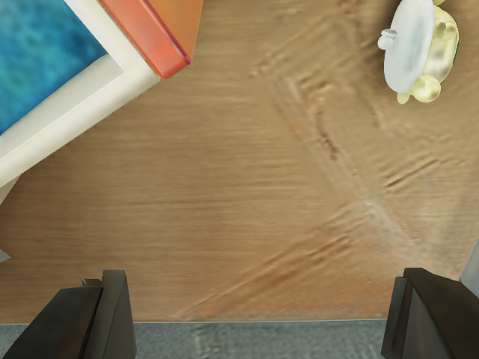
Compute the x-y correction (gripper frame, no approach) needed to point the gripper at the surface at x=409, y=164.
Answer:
Aligning the claw with the surface at x=409, y=164 in the gripper's own frame takes 8.1 cm to the right and 3.3 cm down.
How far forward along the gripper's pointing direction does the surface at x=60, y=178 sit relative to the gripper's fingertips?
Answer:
About 12.8 cm.
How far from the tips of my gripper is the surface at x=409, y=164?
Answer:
Around 15.9 cm to the surface at x=409, y=164.
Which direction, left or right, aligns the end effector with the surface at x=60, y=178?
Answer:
Left for the surface at x=60, y=178.
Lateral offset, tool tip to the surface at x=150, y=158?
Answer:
That's 4.7 cm to the left.
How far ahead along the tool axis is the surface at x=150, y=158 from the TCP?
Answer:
Approx. 12.8 cm.
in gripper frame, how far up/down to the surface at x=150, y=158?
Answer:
The TCP, moving up or down in the gripper's own frame to center on the surface at x=150, y=158, needs to go 2.8 cm down.
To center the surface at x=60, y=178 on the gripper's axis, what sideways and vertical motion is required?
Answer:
Move the gripper 9.3 cm to the left and 3.8 cm down.
